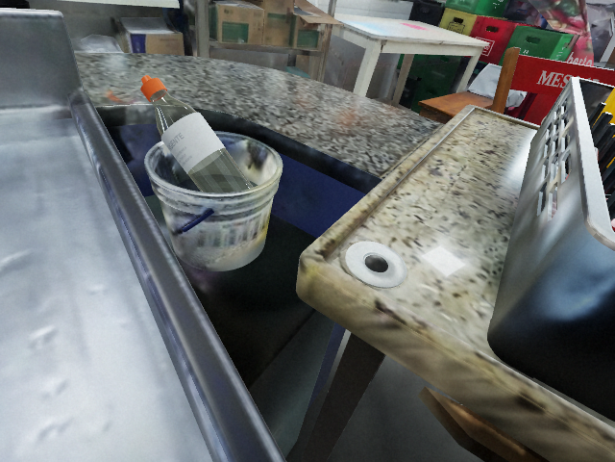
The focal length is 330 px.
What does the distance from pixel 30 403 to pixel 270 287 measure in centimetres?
28.6

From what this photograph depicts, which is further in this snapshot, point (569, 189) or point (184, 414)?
point (569, 189)

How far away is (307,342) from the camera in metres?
0.466

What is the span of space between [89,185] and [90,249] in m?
0.090

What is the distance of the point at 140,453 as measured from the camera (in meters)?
0.154

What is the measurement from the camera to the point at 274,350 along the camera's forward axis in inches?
14.45

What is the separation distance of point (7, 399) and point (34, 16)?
365 mm

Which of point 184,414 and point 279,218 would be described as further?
point 279,218

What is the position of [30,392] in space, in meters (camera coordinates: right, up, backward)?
(-0.141, -0.082, -0.167)

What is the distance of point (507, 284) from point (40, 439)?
28.8 centimetres

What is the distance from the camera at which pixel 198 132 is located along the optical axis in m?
0.386

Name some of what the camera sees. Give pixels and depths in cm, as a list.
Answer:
- white ring (385, 263): 26.4 cm
- clear bottle (204, 146): 38.7 cm

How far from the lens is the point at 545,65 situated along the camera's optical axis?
0.980 metres

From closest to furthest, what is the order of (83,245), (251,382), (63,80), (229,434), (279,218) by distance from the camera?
(229,434), (83,245), (251,382), (63,80), (279,218)

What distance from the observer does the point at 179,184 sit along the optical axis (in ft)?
1.514

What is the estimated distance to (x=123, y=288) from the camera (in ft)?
0.729

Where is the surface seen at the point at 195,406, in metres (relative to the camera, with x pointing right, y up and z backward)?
(-0.054, -0.084, -0.158)

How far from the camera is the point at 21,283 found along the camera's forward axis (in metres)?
0.214
